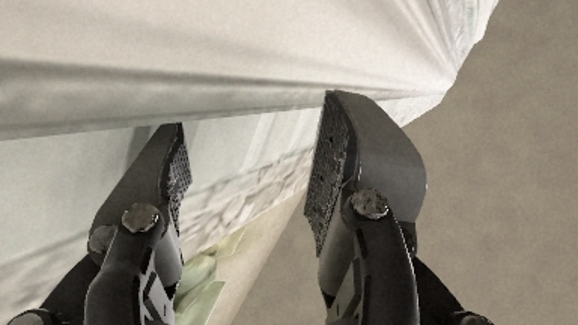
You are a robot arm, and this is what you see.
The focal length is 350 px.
Prompt: What distance is the spot at (86, 322) from the camera at?
Response: 2.3 inches

Prompt: what is the distance from camera to the spot at (384, 51) minus the distance to the spot at (196, 98)
Response: 5.4 inches

Prompt: The spot at (131, 215) is how far from the camera?
Response: 3.1 inches

Prompt: Find the depth of the spot at (116, 116).
Response: 3.3 inches

